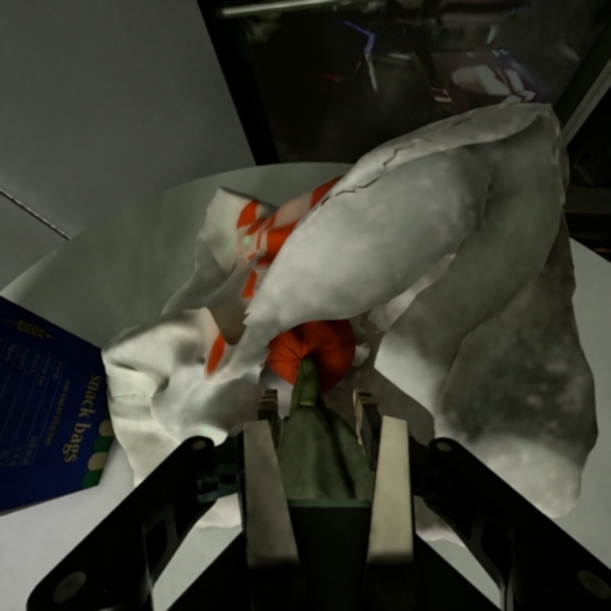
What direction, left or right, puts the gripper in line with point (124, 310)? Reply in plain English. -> Left, judging by the image.
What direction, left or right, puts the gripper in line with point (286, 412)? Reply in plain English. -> Left, judging by the image.
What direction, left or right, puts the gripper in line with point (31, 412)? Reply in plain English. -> Left, judging by the image.
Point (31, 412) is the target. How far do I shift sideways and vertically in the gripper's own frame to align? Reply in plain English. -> The gripper should go 8.5 inches left and 1.3 inches down.
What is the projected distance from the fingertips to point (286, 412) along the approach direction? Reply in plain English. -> Point (286, 412) is 3.5 inches ahead.
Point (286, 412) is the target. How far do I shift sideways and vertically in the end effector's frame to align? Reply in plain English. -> To center point (286, 412) on the tool axis, the gripper moves 1.0 inches left and 2.5 inches down.
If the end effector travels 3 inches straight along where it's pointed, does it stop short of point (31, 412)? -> nope
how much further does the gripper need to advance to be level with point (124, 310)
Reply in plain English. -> About 7.6 inches along the axis.
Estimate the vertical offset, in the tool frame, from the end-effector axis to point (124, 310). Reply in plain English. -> The gripper's vertical error to point (124, 310), expressed in its own frame, is 0.5 inches up.
